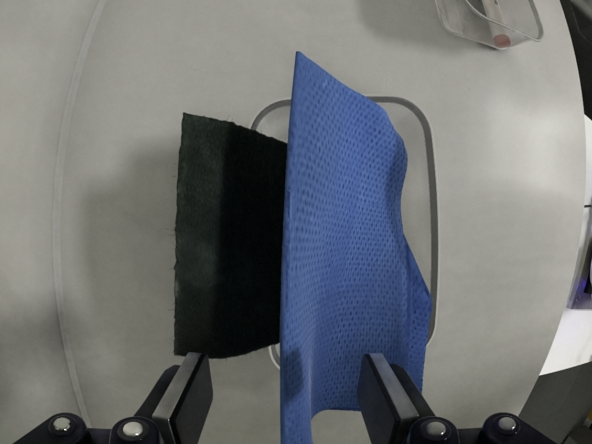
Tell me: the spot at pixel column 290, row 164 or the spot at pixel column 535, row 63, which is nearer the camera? The spot at pixel column 290, row 164.
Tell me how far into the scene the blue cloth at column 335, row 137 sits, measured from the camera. 13.3 cm.
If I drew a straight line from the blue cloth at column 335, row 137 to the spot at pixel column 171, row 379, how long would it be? 12.2 cm.
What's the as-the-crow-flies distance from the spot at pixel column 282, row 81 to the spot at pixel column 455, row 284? 22.2 cm.
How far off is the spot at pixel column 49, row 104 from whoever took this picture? 15.9 cm.
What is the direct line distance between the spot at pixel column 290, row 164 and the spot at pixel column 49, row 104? 22.2 cm.
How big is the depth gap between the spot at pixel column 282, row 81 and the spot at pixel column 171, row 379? 12.2 cm.
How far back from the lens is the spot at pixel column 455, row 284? 22.2 cm.
